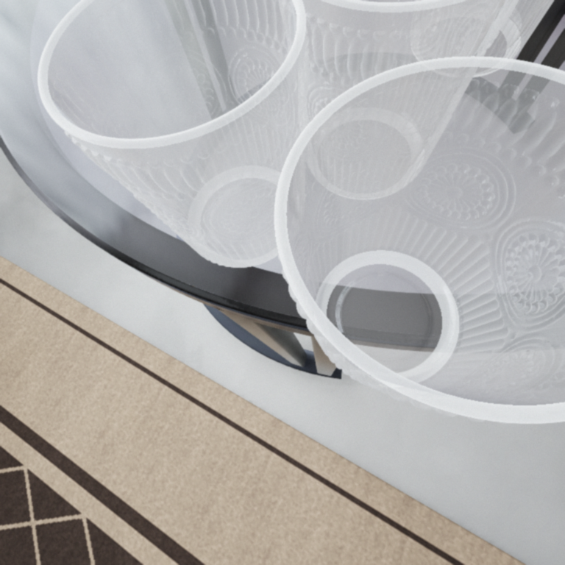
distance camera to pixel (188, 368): 59.0 cm
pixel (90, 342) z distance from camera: 63.3 cm
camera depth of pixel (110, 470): 54.6 cm
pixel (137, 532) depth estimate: 51.0 cm
